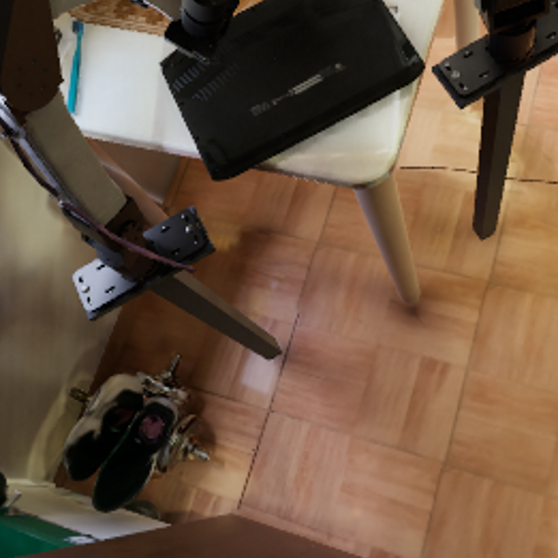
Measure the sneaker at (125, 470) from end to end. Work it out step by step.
Real span ~ 26.9 cm
Opposite edges: (105, 512), (162, 398)
Span in the image = sqrt((162 - 105)**2 + (512 - 398)**2) = 127 px
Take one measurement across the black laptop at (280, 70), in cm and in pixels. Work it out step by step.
Real span ~ 35.8 cm
Opposite edges: (186, 122), (391, 11)
Span in the image = sqrt((391 - 186)**2 + (122 - 11)**2) = 233 px
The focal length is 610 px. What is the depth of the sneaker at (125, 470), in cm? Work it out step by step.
Depth = focal length * real span / span in the image = 610 * 26.9 / 127 = 129.2 cm
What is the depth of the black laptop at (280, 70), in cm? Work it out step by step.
Depth = focal length * real span / span in the image = 610 * 35.8 / 233 = 93.7 cm
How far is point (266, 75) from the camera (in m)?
0.942
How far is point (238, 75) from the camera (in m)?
0.953
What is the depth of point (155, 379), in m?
1.449
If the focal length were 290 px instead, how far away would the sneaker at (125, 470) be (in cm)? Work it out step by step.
Depth = focal length * real span / span in the image = 290 * 26.9 / 127 = 61.4 cm
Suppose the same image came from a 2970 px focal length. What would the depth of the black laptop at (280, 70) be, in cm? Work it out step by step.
Depth = focal length * real span / span in the image = 2970 * 35.8 / 233 = 456.3 cm
